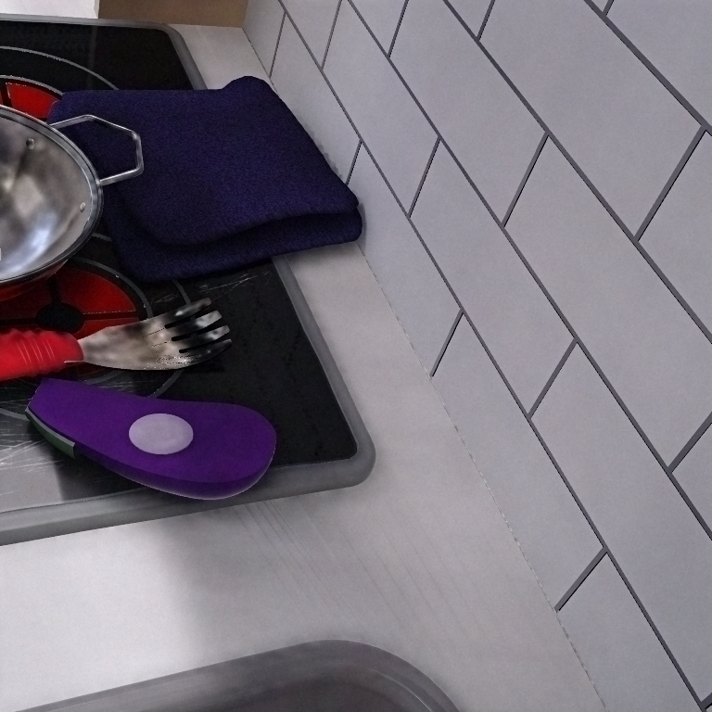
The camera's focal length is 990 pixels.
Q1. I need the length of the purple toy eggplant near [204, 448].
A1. 2.8 in

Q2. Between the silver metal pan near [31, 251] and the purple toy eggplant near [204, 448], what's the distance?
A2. 4.2 in

